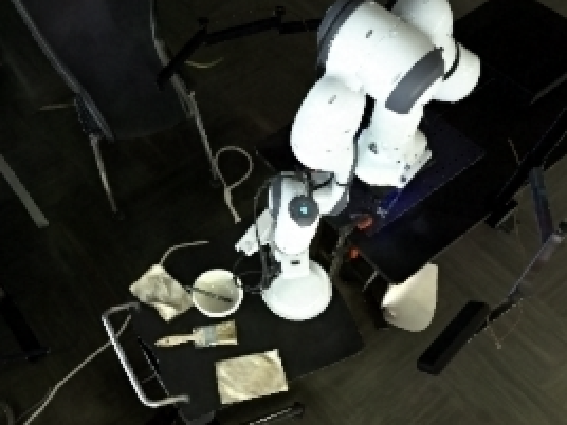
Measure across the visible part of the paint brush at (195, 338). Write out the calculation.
True size ~ 20.0 cm
Edges: (158, 344), (234, 332)
Size in pixels = sqrt((234 - 158)**2 + (344 - 332)**2) = 77 px
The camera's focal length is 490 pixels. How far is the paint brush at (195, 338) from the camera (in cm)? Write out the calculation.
Distance from the camera = focal length * true size / size in pixels = 490 * 20.0 / 77 = 127.3 cm
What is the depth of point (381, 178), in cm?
130.0
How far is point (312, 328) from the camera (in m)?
1.284
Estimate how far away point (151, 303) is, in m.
1.317
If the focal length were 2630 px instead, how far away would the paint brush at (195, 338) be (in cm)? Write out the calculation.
Distance from the camera = focal length * true size / size in pixels = 2630 * 20.0 / 77 = 683.1 cm
